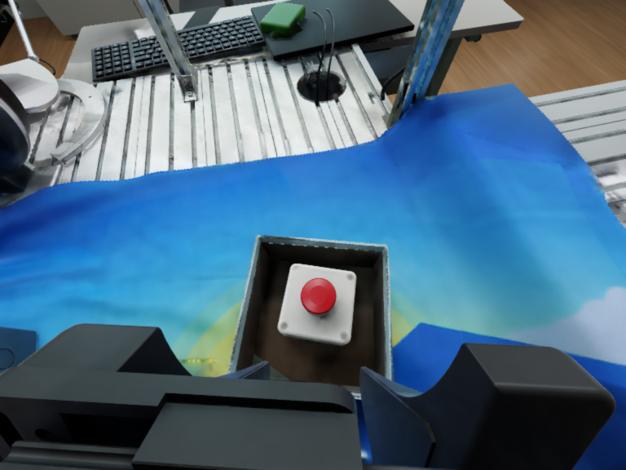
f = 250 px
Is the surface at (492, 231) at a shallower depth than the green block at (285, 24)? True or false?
true

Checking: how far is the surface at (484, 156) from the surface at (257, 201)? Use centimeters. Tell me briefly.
Around 31.8 centimetres.

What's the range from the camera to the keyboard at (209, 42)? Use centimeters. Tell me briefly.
It's about 58.4 centimetres away.

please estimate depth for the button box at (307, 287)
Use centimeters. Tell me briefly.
23.3 centimetres or so.

